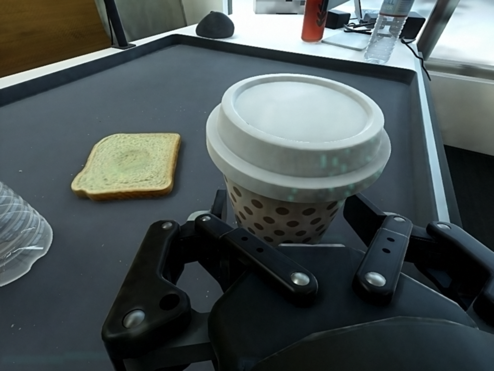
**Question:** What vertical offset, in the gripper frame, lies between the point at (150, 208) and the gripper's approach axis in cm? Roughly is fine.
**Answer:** down: 3 cm

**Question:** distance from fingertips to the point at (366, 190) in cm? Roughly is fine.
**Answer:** approximately 12 cm

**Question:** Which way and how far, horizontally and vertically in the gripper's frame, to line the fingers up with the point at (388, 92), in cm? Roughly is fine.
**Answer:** right: 25 cm, then up: 7 cm

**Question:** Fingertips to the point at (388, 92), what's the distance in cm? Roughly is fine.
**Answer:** approximately 40 cm

